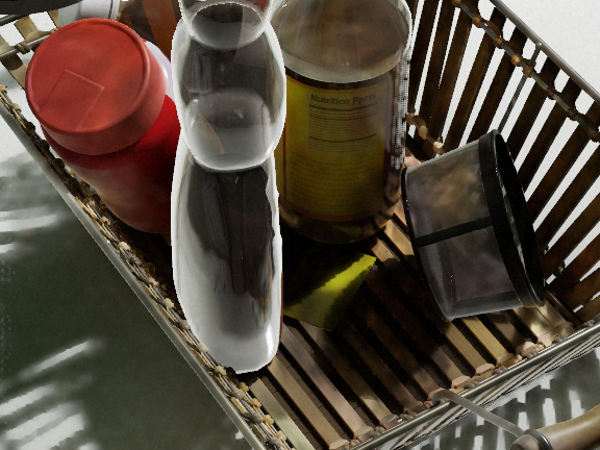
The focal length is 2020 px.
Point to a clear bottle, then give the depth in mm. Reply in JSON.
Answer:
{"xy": [232, 207], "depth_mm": 907}

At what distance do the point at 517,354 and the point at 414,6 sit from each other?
8.18 inches

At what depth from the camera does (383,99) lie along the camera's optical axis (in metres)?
0.967

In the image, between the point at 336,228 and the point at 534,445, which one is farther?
the point at 336,228

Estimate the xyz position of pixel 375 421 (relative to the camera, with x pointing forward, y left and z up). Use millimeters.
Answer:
(975, -36, -95)

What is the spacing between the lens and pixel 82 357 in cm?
100.9

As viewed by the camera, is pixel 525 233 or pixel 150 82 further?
pixel 525 233

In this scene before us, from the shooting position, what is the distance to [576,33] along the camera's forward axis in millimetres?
1165

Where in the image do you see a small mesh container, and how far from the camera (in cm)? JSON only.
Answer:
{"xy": [499, 252], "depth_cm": 95.1}

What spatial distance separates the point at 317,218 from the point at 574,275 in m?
0.133

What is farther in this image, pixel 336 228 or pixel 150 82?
pixel 336 228

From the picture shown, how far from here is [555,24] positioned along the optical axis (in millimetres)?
1171

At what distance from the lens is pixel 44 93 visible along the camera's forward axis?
3.126ft

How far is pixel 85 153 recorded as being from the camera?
0.957 meters

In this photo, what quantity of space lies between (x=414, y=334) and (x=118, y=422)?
0.153 m

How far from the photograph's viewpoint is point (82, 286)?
104.1 centimetres

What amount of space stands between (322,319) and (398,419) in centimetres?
6.9

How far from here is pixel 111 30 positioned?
0.957 m

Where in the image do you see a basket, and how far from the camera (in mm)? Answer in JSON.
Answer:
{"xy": [378, 367], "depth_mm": 993}

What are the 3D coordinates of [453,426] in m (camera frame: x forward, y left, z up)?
(0.980, -0.074, -0.098)
